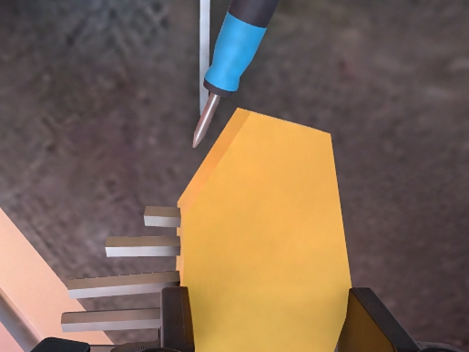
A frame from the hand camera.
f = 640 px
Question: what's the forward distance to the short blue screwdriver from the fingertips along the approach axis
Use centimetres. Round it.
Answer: 14 centimetres.

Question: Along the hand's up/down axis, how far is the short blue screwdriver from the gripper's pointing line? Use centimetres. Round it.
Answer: Up 8 centimetres.

